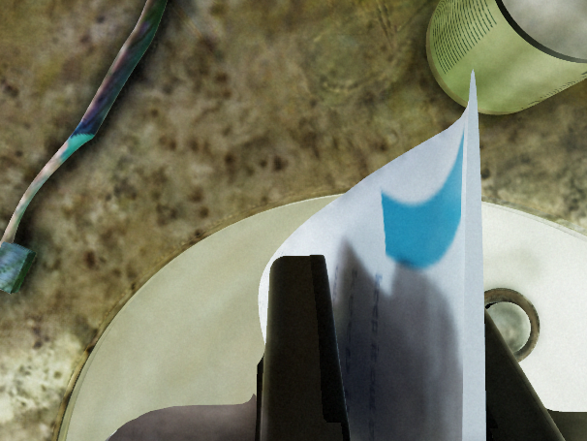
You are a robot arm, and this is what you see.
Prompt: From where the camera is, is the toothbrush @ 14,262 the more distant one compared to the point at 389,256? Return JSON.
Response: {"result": true}

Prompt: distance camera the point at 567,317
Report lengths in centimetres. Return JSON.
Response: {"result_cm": 46.3}

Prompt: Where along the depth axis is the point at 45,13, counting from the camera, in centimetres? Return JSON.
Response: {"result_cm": 30.5}

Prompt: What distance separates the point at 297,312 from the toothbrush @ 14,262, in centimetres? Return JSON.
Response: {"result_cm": 26.5}

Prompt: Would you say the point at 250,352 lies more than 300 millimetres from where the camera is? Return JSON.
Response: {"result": true}

